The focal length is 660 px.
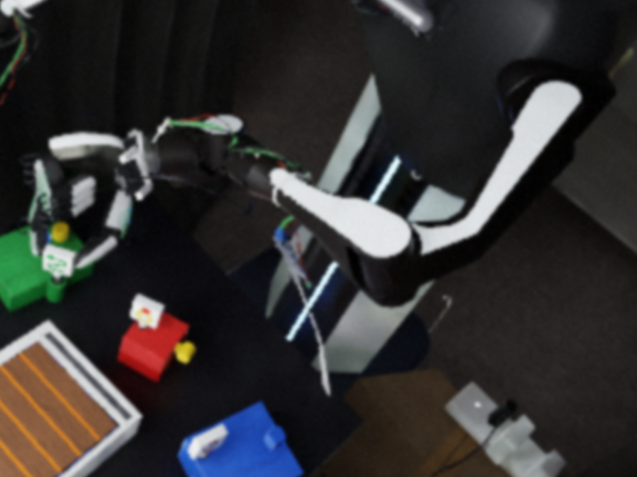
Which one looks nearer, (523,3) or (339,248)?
(339,248)

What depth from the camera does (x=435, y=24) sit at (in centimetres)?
65.4

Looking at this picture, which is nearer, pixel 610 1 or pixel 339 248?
pixel 339 248

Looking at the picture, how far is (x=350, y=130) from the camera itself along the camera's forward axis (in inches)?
47.22

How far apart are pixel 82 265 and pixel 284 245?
25.6 centimetres

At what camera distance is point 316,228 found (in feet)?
2.40

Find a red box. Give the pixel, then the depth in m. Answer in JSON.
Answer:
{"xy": [141, 350], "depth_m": 0.784}

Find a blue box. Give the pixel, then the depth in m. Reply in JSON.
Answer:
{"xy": [267, 467], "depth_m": 0.751}

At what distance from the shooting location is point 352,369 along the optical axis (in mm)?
1513

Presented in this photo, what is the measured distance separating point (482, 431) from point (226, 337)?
1.968ft

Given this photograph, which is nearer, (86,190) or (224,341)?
(86,190)

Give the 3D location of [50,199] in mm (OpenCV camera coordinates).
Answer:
(-302, -45, 751)

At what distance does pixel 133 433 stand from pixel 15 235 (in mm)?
292

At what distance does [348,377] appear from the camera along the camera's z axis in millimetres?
1512

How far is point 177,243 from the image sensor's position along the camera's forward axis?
0.96 metres

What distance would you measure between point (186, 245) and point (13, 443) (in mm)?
360

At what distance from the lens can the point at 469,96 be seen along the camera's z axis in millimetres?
856

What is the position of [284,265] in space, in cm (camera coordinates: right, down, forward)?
(-7.5, 5.8, 149.0)

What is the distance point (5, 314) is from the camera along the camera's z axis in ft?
2.65

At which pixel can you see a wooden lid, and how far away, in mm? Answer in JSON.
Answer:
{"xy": [60, 418], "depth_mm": 709}
